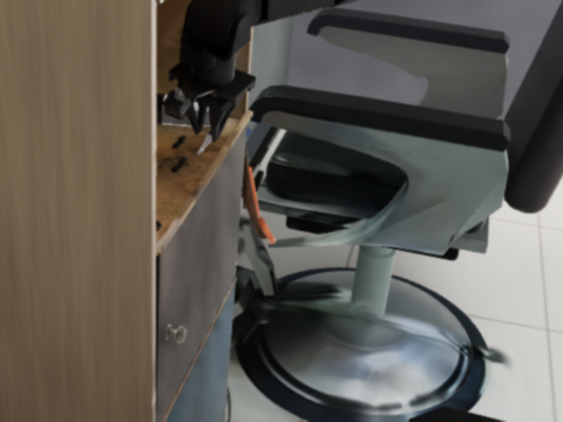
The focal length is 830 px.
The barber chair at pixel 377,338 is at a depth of 2.10 m.
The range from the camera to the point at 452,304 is 2.41 m.
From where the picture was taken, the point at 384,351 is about 2.07 m away.
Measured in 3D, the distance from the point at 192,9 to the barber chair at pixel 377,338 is 1.25 m.
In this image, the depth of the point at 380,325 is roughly 2.14 m.
